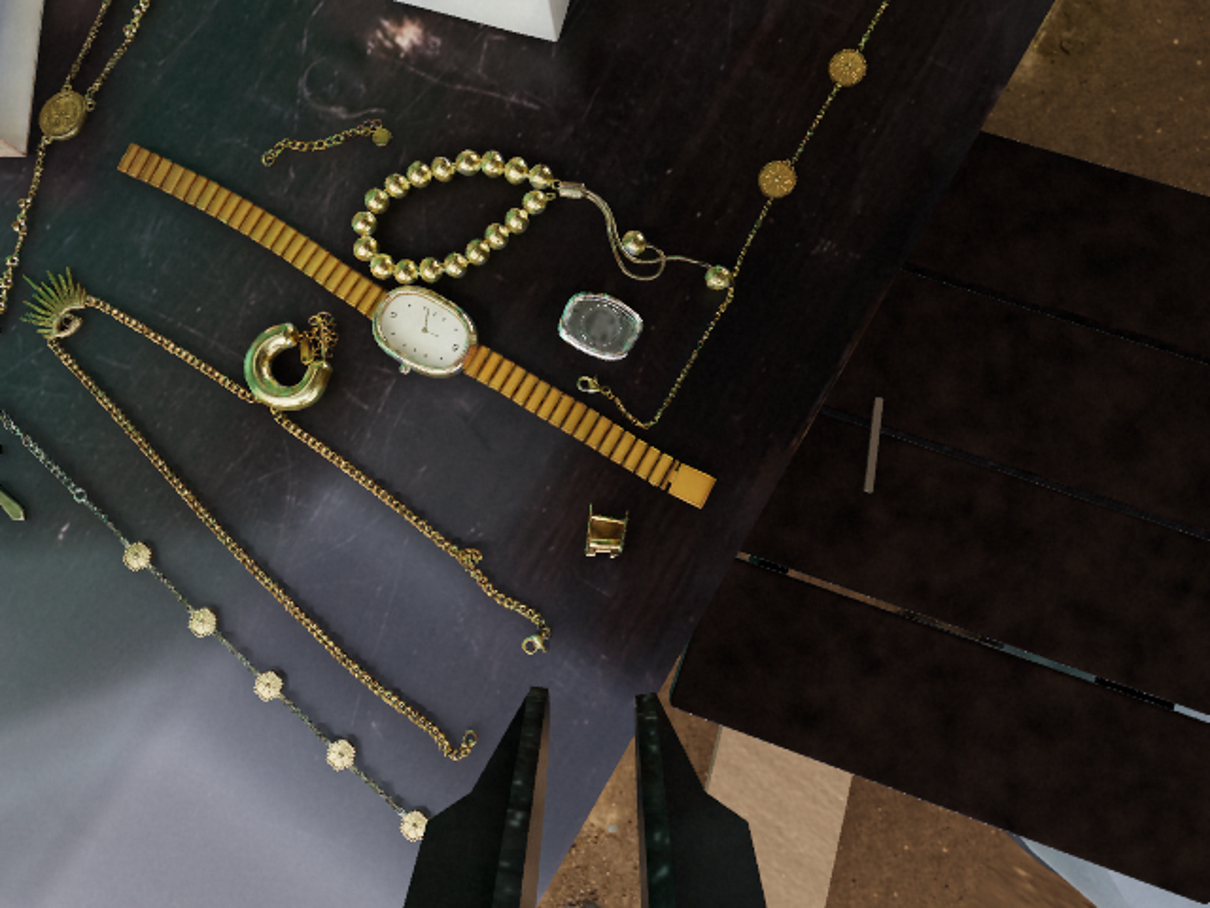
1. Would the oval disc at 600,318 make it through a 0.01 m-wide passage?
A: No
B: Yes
A
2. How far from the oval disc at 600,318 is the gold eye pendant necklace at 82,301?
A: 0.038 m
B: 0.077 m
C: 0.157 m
C
